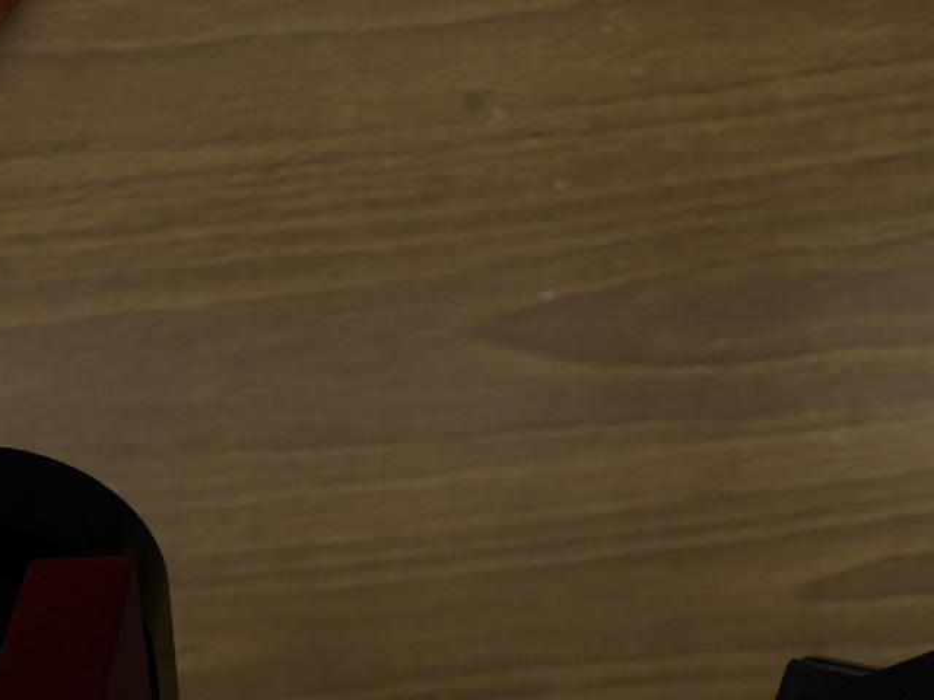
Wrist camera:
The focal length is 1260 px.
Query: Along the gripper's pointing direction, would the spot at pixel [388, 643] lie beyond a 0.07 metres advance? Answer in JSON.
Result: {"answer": true}
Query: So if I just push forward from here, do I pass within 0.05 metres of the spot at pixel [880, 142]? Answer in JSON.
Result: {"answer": false}
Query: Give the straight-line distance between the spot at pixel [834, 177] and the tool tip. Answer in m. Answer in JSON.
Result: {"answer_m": 0.204}
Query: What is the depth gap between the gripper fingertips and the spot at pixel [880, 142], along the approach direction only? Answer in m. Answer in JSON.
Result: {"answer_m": 0.178}
